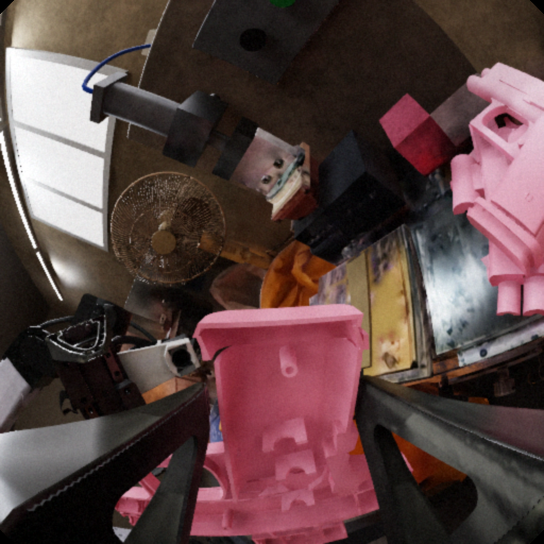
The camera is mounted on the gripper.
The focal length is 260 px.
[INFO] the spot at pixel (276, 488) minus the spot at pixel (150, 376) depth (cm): -15.0
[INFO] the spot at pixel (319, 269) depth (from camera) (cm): 73.9
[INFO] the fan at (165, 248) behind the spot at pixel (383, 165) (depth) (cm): 59.7
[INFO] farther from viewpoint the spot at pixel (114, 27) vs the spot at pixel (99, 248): spot at pixel (99, 248)
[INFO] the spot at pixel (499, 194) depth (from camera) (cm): 8.2
